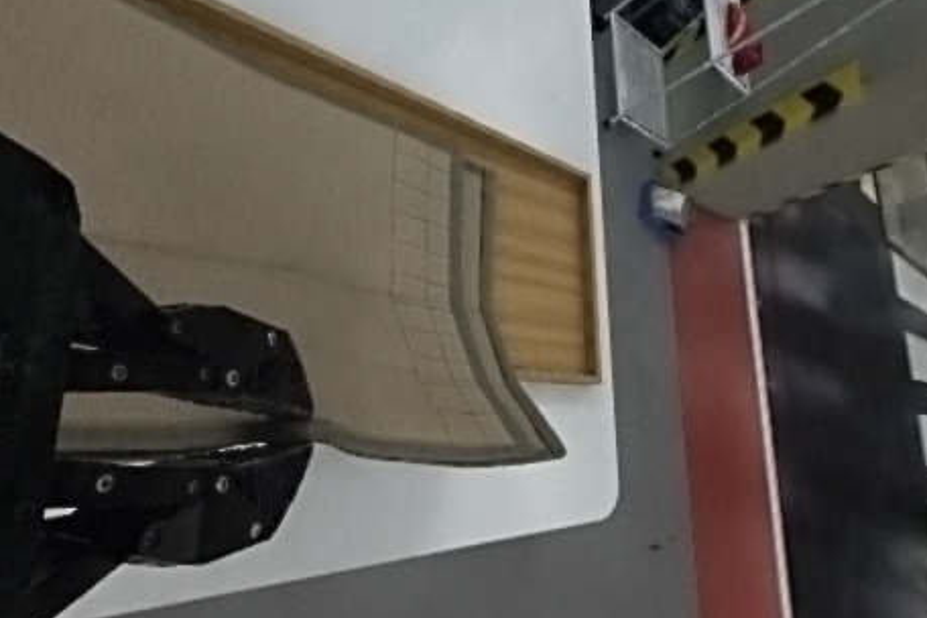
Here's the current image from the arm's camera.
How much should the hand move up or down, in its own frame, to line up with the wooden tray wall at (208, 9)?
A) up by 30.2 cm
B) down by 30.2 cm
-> A) up by 30.2 cm
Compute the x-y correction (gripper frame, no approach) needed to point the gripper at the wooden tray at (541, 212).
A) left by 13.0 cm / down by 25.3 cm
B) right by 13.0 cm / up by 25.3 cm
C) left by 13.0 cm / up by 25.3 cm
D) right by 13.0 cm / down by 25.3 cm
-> B) right by 13.0 cm / up by 25.3 cm
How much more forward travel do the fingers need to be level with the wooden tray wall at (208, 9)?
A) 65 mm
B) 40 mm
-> A) 65 mm
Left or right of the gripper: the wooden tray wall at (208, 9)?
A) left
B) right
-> A) left
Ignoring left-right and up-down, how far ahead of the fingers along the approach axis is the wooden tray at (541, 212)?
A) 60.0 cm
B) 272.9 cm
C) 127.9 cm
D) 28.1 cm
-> D) 28.1 cm
